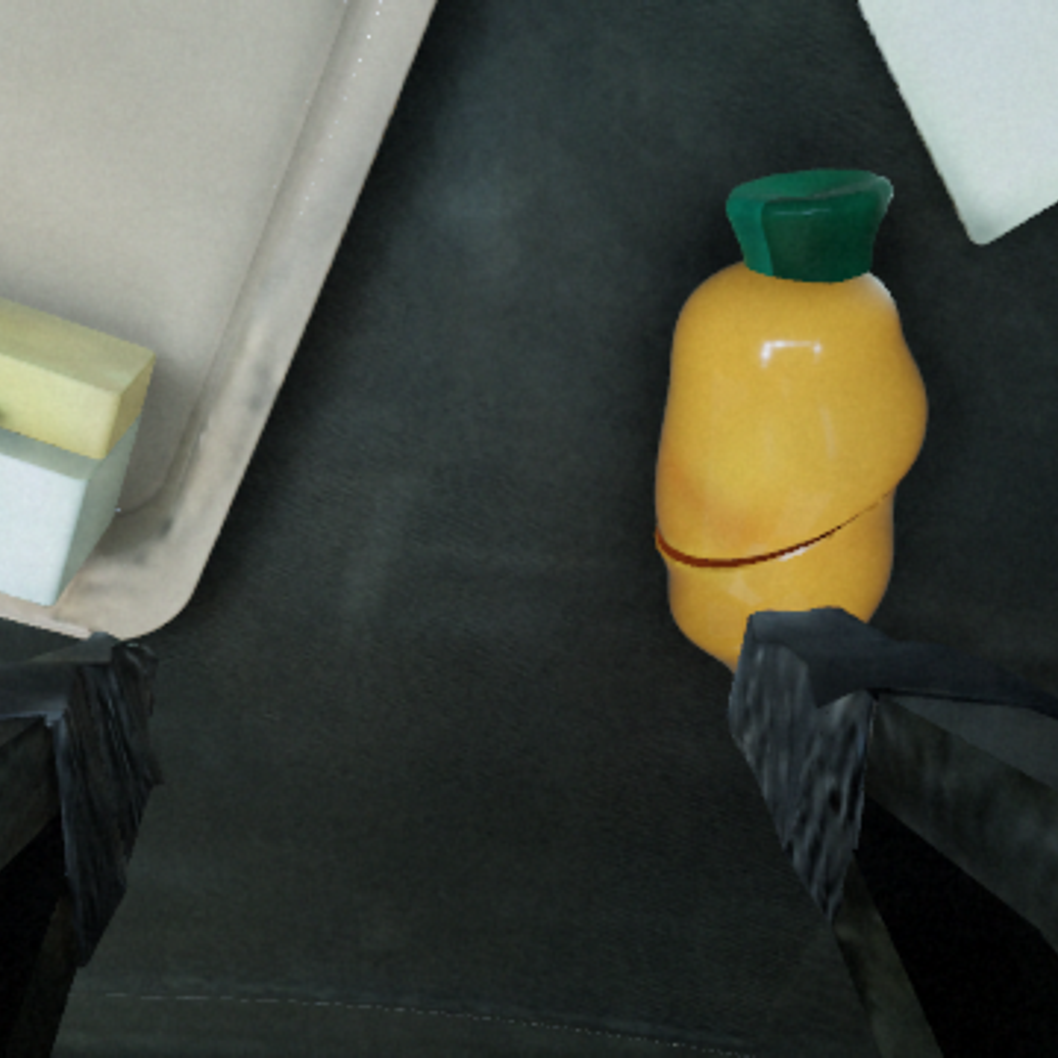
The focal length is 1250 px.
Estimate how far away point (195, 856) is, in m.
0.247
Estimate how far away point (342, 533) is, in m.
0.218
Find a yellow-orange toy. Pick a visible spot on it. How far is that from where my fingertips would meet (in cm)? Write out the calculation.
Where the fingertips would meet: at (446, 668), depth ≈ 13.1 cm
Yellow-orange toy: at (815, 459), depth ≈ 16.8 cm
Forward = object depth − fingertip depth = 16.8 − 13.1 = 3.7 cm
Right of the fingertips ≈ 5.1 cm
Down from the fingertips ≈ -2.4 cm
Straight-line distance = √(forward² + right² + down²) = √(3.7² + 5.1² + (-2.4)²) = 6.7 cm
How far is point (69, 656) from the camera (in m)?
0.116
